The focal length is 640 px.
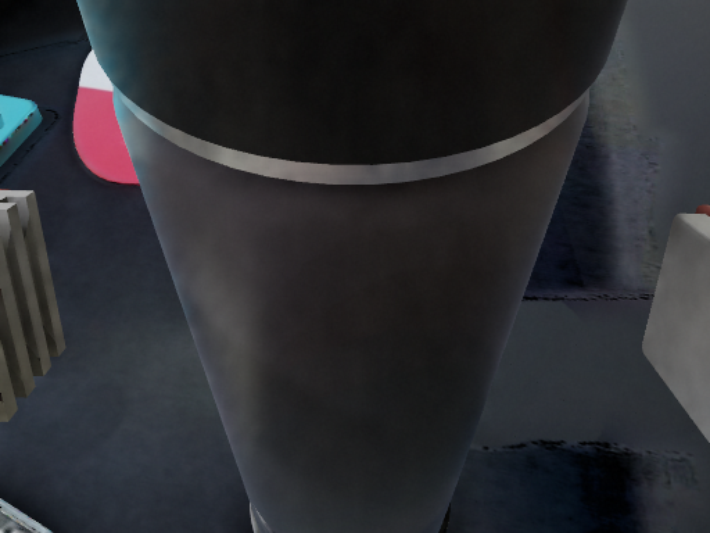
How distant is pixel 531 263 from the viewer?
72mm

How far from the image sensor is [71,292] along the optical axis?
0.682ft

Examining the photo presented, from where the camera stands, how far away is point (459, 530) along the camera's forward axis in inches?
6.35

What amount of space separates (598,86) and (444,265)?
0.844ft

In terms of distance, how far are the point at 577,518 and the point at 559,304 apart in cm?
6.8

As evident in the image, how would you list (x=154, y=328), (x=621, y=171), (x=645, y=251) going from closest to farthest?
(x=154, y=328), (x=645, y=251), (x=621, y=171)

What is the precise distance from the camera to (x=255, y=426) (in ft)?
0.289

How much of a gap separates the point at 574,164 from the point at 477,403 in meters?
0.181

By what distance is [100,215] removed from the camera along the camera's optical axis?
22.9 cm

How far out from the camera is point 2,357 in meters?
0.064

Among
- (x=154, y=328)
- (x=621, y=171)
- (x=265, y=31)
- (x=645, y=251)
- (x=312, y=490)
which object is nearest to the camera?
(x=265, y=31)

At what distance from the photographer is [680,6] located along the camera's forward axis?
32.5cm

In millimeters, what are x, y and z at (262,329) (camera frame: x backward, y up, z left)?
(-66, -7, 9)

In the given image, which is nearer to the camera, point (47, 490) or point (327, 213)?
point (327, 213)

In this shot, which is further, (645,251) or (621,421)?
(645,251)

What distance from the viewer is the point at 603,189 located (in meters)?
0.240

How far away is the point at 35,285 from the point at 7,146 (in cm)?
20.7

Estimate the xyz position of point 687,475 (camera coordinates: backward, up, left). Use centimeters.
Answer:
(-17.1, -5.6, -8.9)

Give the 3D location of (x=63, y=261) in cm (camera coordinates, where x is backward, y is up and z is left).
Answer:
(-21.6, 0.2, 9.9)

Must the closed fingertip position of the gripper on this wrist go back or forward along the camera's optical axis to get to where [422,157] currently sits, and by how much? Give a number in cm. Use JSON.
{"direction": "back", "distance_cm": 2.8}

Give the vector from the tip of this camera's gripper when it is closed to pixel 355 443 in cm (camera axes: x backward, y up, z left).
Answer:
(-0.9, -2.2, 0.0)

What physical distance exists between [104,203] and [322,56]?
214mm

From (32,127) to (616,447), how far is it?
0.243 m

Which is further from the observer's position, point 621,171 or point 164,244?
point 621,171

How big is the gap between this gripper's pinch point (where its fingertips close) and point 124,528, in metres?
0.123

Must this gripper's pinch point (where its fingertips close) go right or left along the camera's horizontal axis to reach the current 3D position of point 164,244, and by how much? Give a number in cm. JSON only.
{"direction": "left", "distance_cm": 2.1}

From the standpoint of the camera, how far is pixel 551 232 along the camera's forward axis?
0.226 meters
